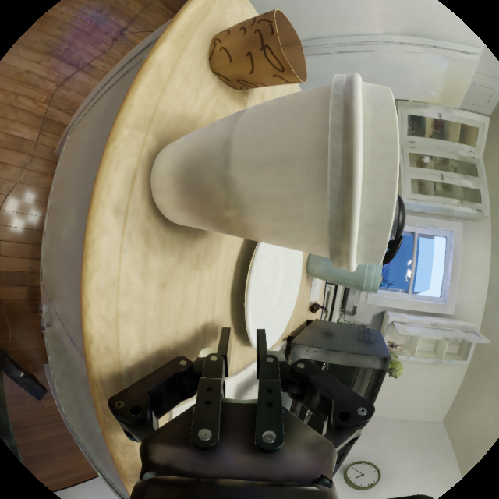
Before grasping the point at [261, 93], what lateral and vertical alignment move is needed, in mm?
19 right, 242 up
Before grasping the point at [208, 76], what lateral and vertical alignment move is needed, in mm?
28 left, 213 up
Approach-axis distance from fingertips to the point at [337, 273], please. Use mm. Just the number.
239
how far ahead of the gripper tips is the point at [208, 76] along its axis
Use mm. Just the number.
7
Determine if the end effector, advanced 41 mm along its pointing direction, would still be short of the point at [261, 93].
Yes.
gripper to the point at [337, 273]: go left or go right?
right
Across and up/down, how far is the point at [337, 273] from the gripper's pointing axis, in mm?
180 right, 21 down
